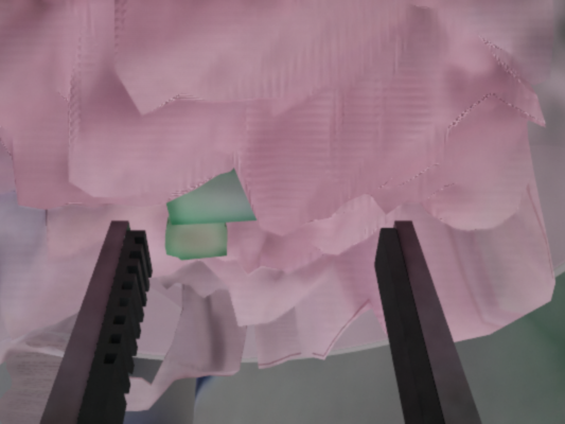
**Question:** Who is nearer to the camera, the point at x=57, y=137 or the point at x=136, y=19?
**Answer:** The point at x=136, y=19 is nearer the lens.

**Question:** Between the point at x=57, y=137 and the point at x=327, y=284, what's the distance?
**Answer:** I get 10.1 cm.

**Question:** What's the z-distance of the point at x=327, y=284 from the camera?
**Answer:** Depth: 18.9 cm.

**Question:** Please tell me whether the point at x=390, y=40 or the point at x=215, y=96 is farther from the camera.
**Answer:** That's the point at x=390, y=40.

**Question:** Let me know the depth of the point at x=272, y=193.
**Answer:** Maybe 10.1 cm.

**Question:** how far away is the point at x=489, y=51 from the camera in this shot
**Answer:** Approximately 11.5 cm.

